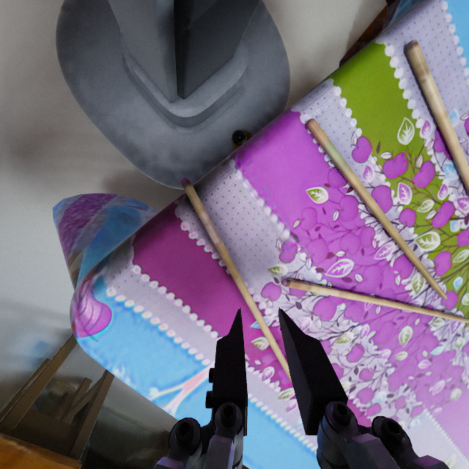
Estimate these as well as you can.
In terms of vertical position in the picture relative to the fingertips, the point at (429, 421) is further down.
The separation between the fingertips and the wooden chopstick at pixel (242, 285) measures 3.6 centimeters.
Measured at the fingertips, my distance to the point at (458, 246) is 22.8 centimeters.
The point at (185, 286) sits 6.6 centimeters from the gripper's fingertips.
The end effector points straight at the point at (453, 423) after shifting 28.1 centimeters to the right and 24.0 centimeters down.
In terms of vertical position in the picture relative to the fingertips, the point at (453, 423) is further down.
